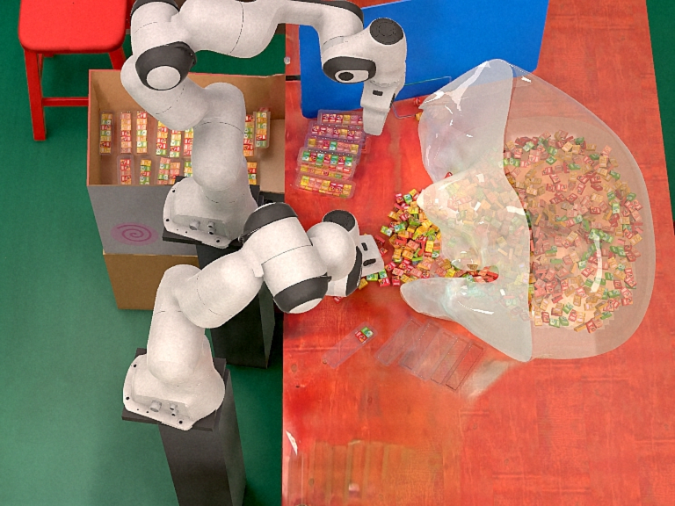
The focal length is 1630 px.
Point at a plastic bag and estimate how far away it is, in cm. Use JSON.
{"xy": [606, 252], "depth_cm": 366.5}
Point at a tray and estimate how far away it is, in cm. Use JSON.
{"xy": [464, 341], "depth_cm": 368.3}
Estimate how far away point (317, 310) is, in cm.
373.1
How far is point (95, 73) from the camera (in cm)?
413.1
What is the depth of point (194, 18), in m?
3.220
